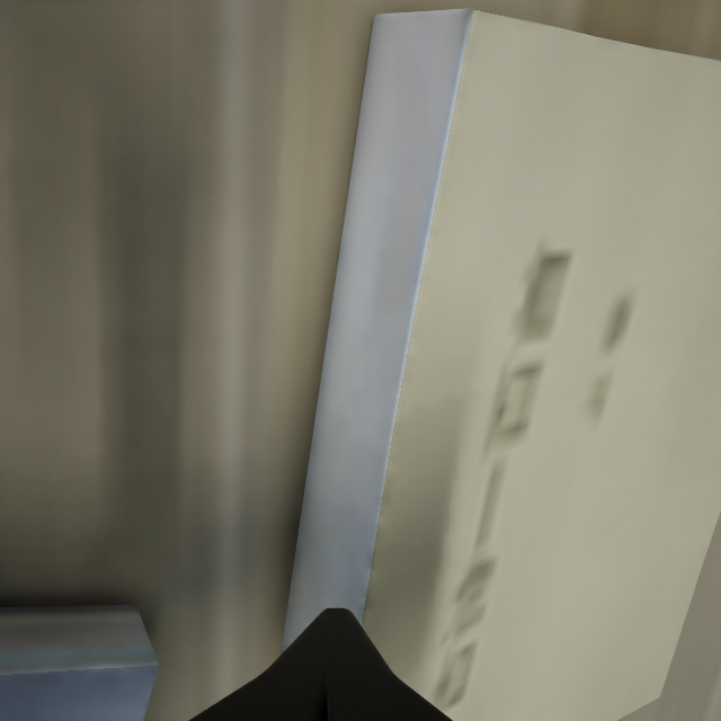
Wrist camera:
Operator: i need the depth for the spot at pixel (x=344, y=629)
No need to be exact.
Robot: 10 centimeters.
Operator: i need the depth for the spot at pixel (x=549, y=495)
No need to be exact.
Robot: 18 centimeters.
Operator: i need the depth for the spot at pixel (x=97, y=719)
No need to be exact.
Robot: 14 centimeters.
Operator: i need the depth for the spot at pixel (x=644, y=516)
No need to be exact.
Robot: 20 centimeters.
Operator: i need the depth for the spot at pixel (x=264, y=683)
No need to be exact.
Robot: 8 centimeters.
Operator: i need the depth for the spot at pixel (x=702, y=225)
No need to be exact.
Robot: 17 centimeters.
